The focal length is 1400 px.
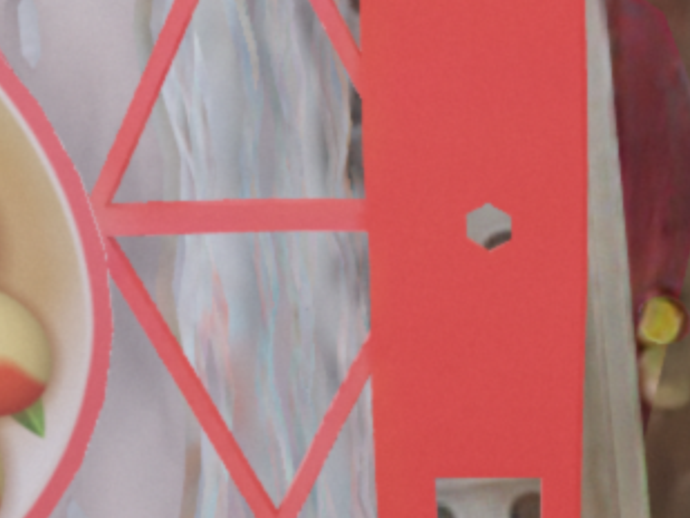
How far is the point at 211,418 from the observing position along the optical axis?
0.586 feet

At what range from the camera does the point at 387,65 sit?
16.8cm

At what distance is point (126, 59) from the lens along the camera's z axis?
179 mm

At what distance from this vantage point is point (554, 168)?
0.168 metres

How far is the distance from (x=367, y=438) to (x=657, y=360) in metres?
0.323

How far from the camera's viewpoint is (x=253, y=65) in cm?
23.7

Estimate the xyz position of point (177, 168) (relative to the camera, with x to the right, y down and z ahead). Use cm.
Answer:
(-2.1, -1.2, 18.4)

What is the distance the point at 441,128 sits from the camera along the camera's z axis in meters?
0.169

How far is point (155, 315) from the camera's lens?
6.97 inches

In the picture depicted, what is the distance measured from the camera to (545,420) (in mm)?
174

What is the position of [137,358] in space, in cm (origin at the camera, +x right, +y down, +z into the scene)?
(-2.7, 1.3, 18.6)
